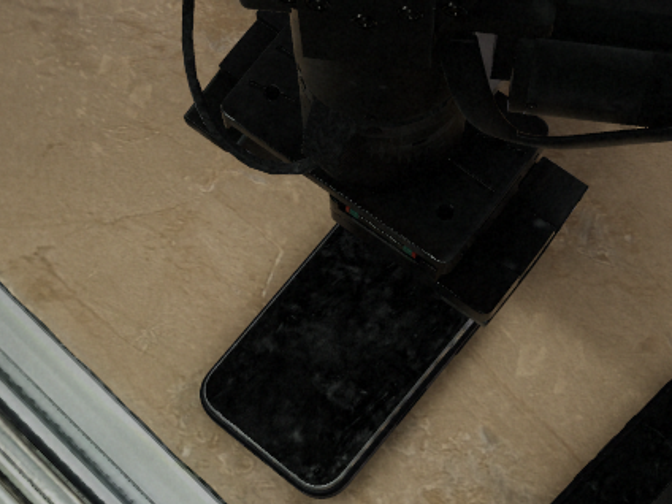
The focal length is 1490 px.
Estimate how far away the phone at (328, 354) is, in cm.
63.9
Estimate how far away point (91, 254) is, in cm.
66.4
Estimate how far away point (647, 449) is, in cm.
60.1
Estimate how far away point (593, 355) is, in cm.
63.4
